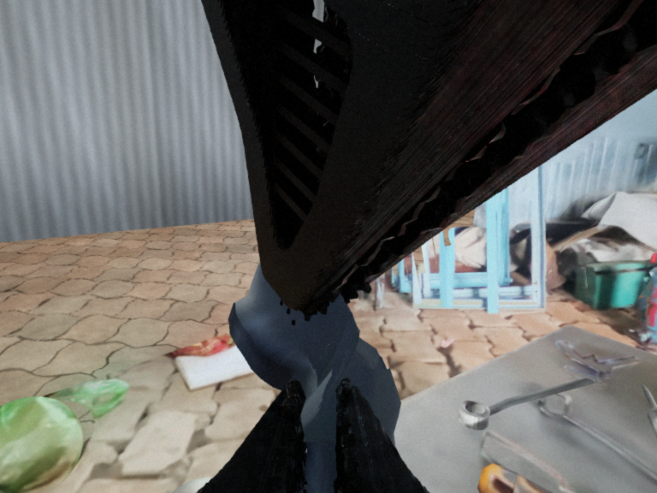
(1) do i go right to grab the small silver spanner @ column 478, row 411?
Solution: Yes
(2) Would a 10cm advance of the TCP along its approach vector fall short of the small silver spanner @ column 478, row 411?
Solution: Yes
